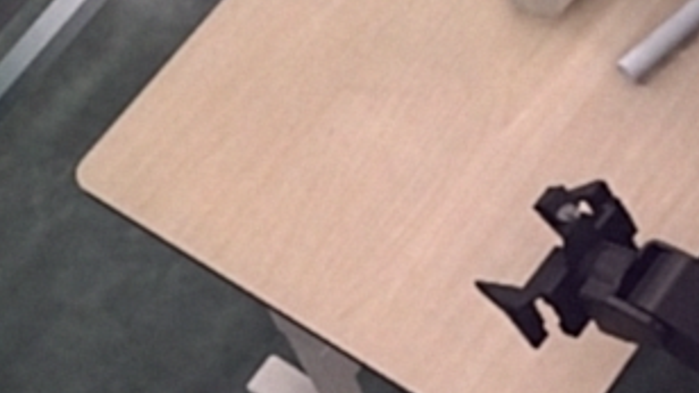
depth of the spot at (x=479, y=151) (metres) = 1.64
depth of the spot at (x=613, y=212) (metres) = 1.38
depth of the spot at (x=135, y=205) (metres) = 1.69
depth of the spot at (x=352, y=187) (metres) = 1.65
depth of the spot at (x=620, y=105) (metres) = 1.64
